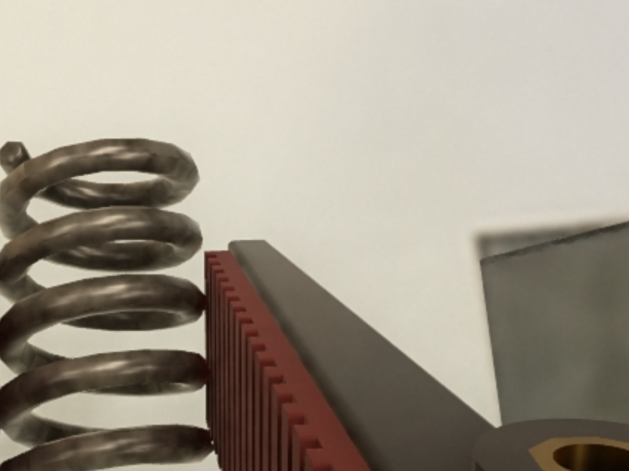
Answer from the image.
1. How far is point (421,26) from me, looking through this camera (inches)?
8.2 inches
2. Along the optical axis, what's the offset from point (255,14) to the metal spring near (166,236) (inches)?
-3.6 inches
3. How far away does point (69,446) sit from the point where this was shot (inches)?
3.9 inches
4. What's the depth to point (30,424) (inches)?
4.5 inches
